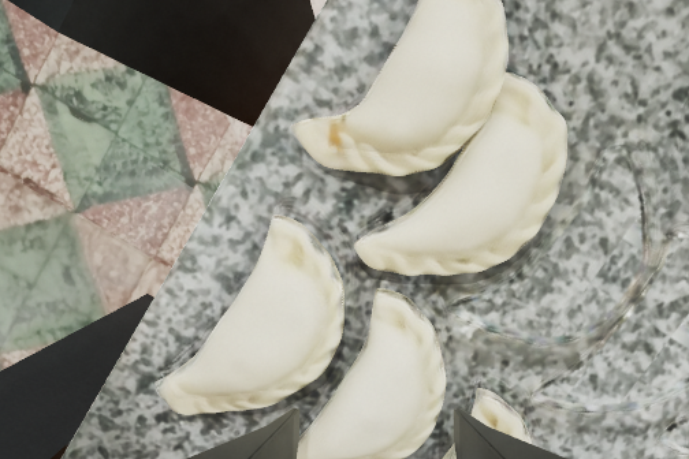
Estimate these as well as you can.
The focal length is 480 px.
measured fingertip distance to pixel (280, 258) = 7.7 cm
L/R offset from the gripper to pixel (200, 73) = Left: 12.8 cm
tool tip to pixel (200, 73) along axis = 14.5 cm
Image up/down needed from the gripper's centerline for pixel (200, 73) = Up
